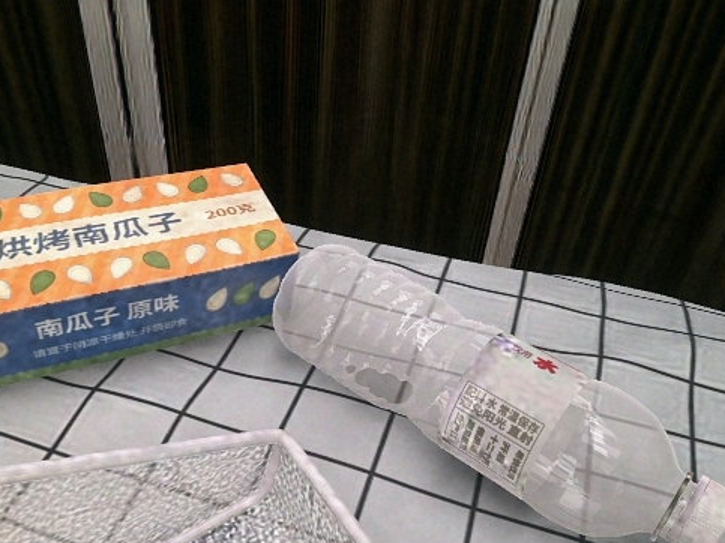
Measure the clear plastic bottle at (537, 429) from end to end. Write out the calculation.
True span ≈ 19.3 cm
Opposite edges: (277, 293), (684, 506)
Span in the image = √((684 - 277)² + (506 - 293)²) = 459 px
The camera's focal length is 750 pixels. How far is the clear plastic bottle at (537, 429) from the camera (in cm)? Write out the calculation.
Depth = focal length × true span / span in the image = 750 × 19.3 / 459 = 31.5 cm
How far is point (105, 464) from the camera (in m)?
0.248
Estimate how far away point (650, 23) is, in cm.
78.3
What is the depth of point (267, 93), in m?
0.796
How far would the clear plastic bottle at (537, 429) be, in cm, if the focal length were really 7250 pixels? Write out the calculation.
Depth = focal length × true span / span in the image = 7250 × 19.3 / 459 = 304.8 cm
